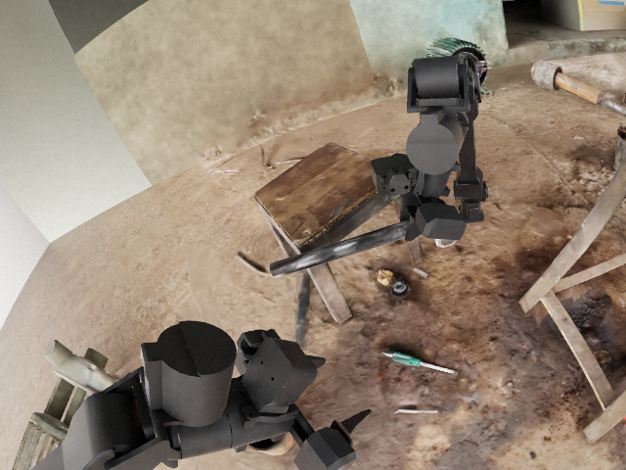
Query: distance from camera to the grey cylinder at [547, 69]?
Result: It's 1.10m away.
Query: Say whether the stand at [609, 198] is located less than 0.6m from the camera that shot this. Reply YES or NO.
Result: YES
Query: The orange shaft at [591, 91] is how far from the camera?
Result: Around 0.96m.
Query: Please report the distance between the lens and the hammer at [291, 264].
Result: Close to 0.51m.
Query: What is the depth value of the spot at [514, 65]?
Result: That's 1.48m.
